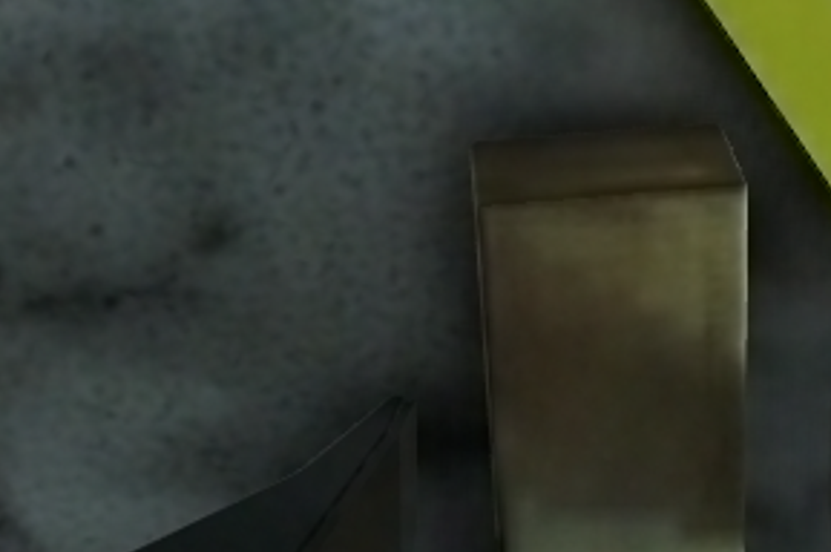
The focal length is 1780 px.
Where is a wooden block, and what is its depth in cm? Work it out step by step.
Location: (570, 274)
Edges: (489, 440), (744, 423)
Apparent size = √((744 − 489)² + (440 − 423)²) = 256 px
Real size ≈ 2.5 cm
Distance from the camera = focal length × real size ÷ apparent size = 1780 × 2.5 ÷ 256 = 17.4 cm
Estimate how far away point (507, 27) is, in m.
0.166
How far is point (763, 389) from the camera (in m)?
0.188
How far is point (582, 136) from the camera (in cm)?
17.0
